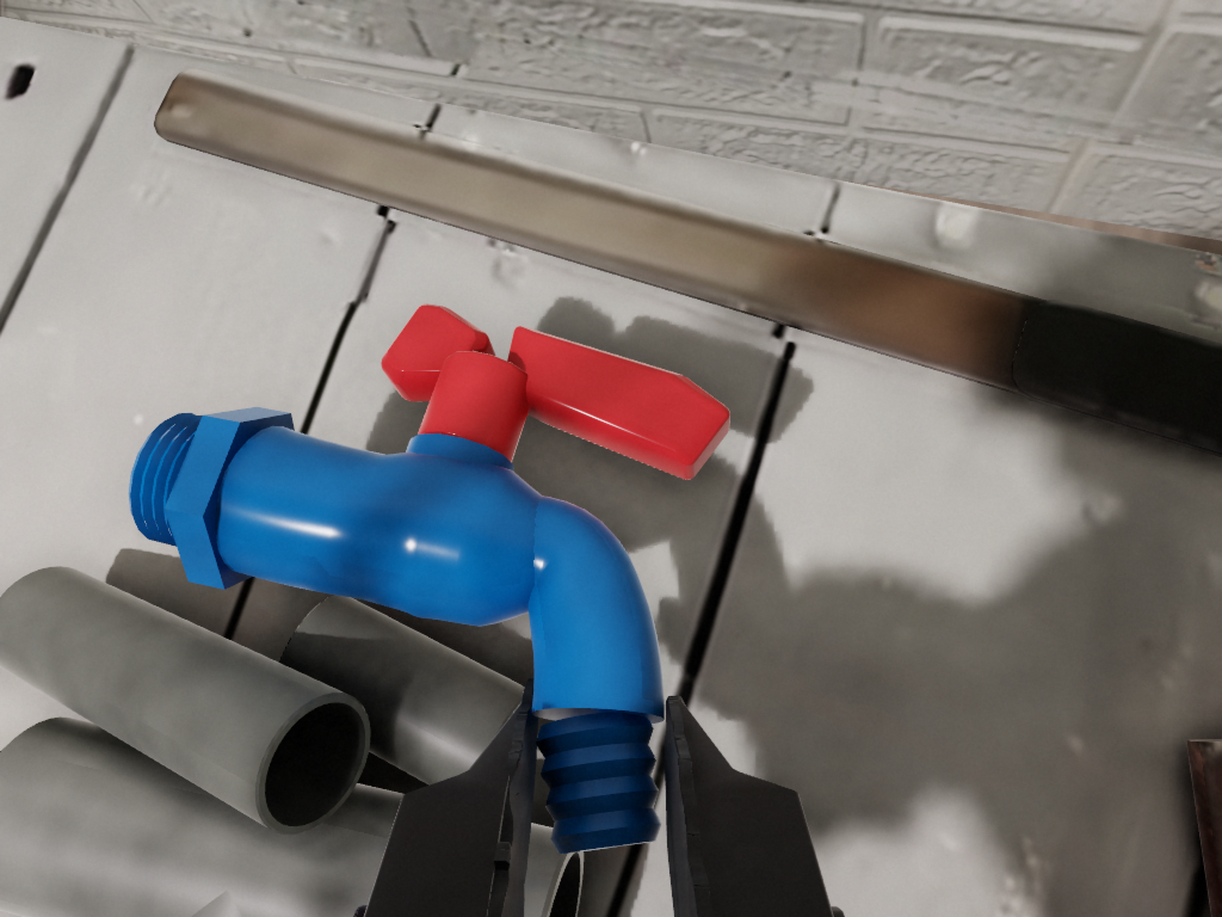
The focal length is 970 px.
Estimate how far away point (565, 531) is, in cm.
13.5
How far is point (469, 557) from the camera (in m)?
0.132
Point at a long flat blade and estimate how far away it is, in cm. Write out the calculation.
Location: (309, 134)
Edges: (685, 296), (711, 209)
Apparent size = sqrt((711 - 685)^2 + (296 - 209)^2) = 91 px
True size: about 1.9 cm
Depth = focal length * true size / apparent size = 970 * 1.9 / 91 = 20.3 cm
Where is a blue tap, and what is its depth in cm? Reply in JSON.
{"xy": [334, 515], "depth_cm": 13.5}
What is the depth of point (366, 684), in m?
0.162
